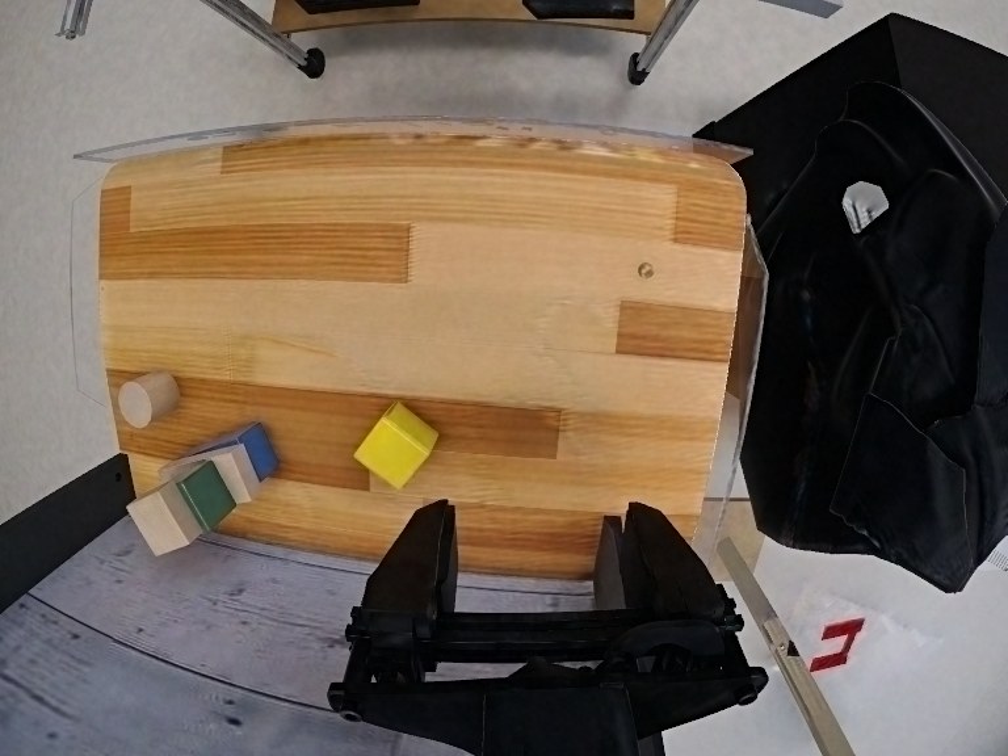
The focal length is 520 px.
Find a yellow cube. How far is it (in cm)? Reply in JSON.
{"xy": [397, 458], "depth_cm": 25.3}
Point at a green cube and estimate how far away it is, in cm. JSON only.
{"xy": [209, 482], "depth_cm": 23.3}
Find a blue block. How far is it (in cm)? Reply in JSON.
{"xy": [253, 446], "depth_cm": 26.7}
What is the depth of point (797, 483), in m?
0.428
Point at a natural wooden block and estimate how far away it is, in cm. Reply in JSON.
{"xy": [171, 525], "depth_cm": 20.4}
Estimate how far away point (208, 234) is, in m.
0.259
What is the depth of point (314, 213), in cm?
25.4
